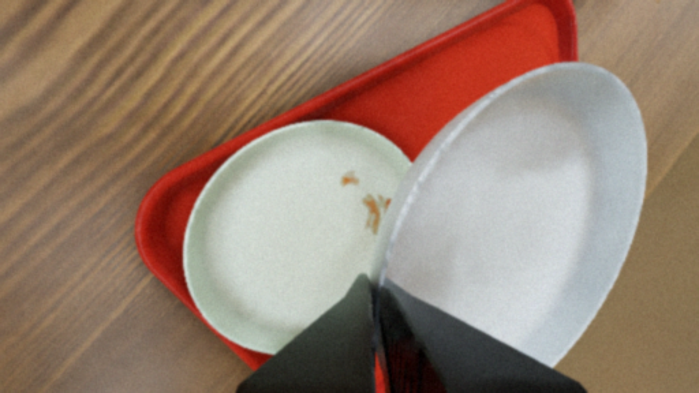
is pixel (613, 326) closer than 800 mm to the camera
Answer: Yes
is pixel (691, 153) closer than 240 mm to the camera
Answer: No
is pixel (133, 14) closer than 300 mm to the camera
Answer: Yes
is pixel (171, 51) closer than 75 mm to the camera
Answer: No
is pixel (131, 322) closer than 260 mm to the camera
Answer: Yes
is pixel (613, 309) closer than 700 mm to the camera
Answer: Yes
